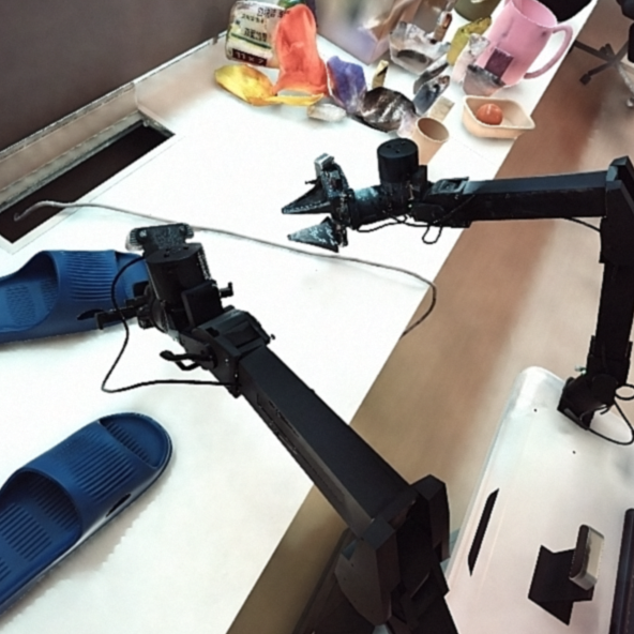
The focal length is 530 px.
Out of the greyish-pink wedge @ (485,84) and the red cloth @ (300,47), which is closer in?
red cloth
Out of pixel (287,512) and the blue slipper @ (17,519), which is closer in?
blue slipper @ (17,519)
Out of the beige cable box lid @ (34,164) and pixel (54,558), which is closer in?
pixel (54,558)
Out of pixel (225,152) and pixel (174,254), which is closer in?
pixel (174,254)
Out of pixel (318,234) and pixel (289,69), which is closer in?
pixel (318,234)
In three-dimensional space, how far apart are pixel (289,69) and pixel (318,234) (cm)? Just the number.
46.1
